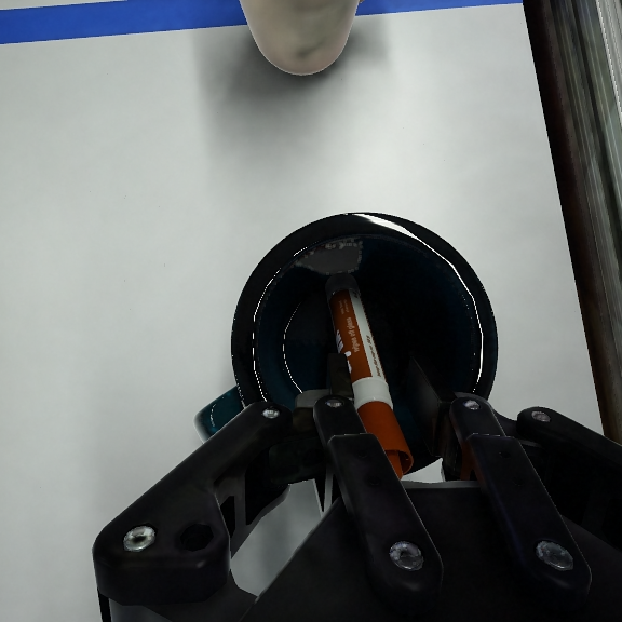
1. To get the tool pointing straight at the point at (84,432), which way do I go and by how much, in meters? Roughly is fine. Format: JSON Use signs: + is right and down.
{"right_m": -0.16, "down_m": 0.06}
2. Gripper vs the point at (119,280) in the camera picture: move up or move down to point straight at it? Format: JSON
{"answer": "up"}
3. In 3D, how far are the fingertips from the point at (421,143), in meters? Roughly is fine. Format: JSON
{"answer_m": 0.17}
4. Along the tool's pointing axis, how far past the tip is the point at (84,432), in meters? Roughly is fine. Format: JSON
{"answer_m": 0.06}
